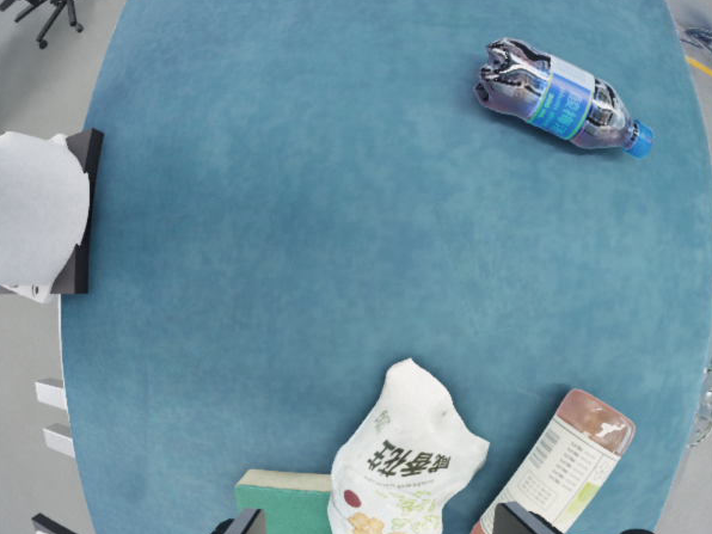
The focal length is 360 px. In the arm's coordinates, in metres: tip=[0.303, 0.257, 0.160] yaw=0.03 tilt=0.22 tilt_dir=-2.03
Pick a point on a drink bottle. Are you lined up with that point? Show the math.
Drink bottle: pixel (588, 106)
Going straight down, the gripper lands at: (387, 411)
Offset right in the picture ≈ 0.144 m
Offset up in the picture ≈ 0.219 m
Picture right, in the arm's axes = (cos(yaw), sin(yaw)) = (cos(0.03), sin(0.03)) = (1.000, 0.030)
Picture up, in the arm's axes = (-sin(yaw), cos(yaw)) = (-0.030, 1.000)
Move = offset right × picture right + offset up × picture up = 0.144 × (1.000, 0.030) + 0.219 × (-0.030, 1.000) = (0.137, 0.223) m
Goal = tip + move = (0.303, 0.257) + (0.137, 0.223) = (0.440, 0.480) m
Length of the move = √(0.137² + 0.223²) = 0.262 m
Lined up (within 0.02 m)? 0.262 ≥ 0.02, so no
